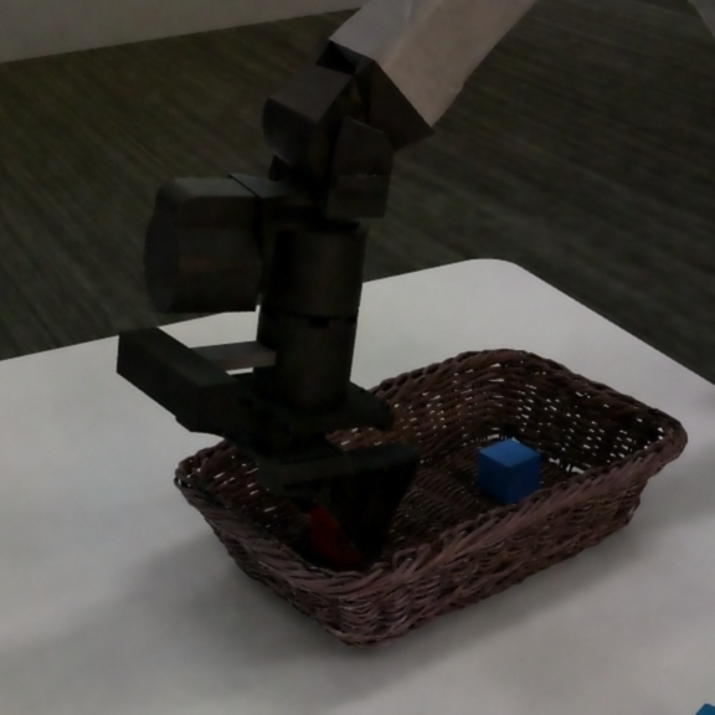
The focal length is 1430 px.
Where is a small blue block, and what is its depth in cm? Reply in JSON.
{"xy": [510, 463], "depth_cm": 92.7}
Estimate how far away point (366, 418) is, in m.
0.820
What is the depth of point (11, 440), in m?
1.096
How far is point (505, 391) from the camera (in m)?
1.019
